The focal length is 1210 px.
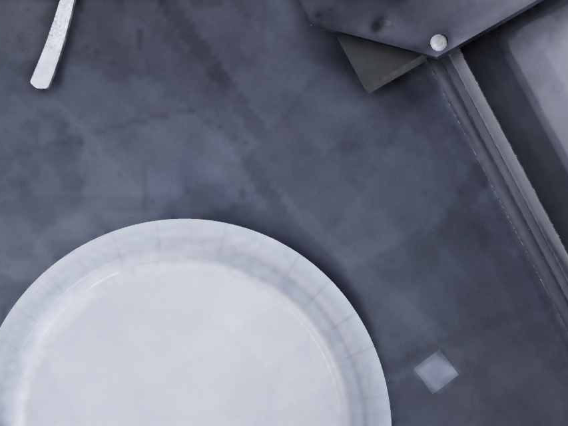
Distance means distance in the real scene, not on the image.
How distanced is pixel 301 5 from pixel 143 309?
0.22 meters

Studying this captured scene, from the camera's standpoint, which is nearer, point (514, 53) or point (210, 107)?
point (514, 53)

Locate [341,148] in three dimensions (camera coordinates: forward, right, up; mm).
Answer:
(798, 38, 42)

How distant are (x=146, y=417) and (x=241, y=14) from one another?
0.28 m

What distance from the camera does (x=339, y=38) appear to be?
773 mm

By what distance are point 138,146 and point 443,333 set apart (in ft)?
0.81

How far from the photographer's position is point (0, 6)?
0.88 meters

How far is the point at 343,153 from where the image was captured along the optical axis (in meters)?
0.80

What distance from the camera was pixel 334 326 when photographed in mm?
778

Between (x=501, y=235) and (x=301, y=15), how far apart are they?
200 mm

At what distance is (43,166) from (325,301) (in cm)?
22.9

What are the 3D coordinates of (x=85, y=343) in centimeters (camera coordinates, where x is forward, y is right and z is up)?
(75.4, -12.3, -8.1)

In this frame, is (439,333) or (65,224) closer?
(439,333)

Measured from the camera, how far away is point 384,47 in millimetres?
765

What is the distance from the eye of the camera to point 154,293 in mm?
759

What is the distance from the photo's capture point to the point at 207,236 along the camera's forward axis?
78.3 centimetres

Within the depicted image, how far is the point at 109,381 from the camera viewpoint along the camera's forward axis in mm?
751

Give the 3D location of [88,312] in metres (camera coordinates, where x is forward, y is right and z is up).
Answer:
(0.756, -0.122, -0.062)

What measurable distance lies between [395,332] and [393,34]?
0.19m

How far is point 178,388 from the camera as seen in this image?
2.465ft

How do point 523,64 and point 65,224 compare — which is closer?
point 523,64
